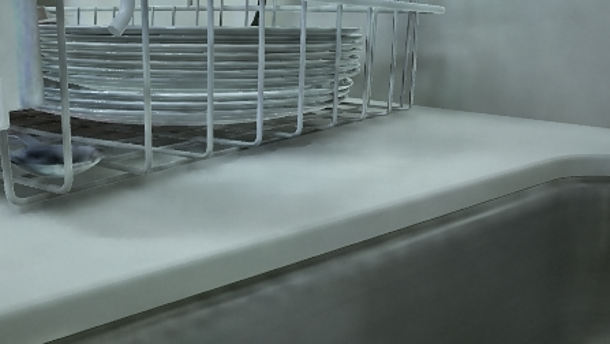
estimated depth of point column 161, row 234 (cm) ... 22.7
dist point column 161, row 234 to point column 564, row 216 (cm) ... 26.6
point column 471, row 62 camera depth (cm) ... 58.5
